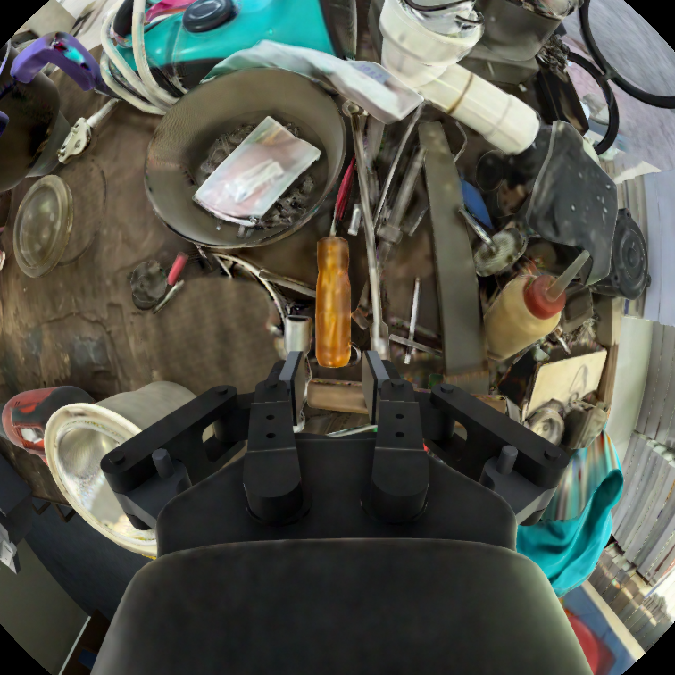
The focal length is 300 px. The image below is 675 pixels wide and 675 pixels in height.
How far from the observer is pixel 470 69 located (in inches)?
7.00

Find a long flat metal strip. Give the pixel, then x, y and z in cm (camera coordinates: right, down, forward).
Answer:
(471, 374), at (10.0, 2.8, 21.1)

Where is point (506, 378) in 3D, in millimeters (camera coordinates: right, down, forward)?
(145, 35, 232)

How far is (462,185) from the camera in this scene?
21.3 centimetres

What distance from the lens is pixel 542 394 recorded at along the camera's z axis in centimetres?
23.5

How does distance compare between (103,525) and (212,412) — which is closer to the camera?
(212,412)

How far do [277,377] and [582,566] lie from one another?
1.014 feet

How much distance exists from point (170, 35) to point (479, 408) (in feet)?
1.013

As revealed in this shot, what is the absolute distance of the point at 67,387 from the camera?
202mm

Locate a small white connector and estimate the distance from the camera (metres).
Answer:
(75, 146), 0.172 metres

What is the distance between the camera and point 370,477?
0.223 feet

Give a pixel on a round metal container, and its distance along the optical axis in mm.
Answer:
[172,204], 190 mm

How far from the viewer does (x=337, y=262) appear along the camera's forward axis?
0.669 feet

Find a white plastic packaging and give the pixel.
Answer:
(312, 63)

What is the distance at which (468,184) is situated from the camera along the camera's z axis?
0.214m

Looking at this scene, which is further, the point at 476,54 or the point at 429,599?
the point at 476,54

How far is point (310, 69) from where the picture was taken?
145 millimetres

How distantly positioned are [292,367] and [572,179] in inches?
9.35

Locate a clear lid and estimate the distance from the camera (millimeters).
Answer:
[43, 238], 186 millimeters

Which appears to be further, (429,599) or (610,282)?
(610,282)

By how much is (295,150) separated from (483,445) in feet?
0.736

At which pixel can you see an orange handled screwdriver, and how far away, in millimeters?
(334, 346), 210 millimeters

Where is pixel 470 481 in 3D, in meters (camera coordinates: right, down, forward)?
(0.032, 0.035, 0.064)
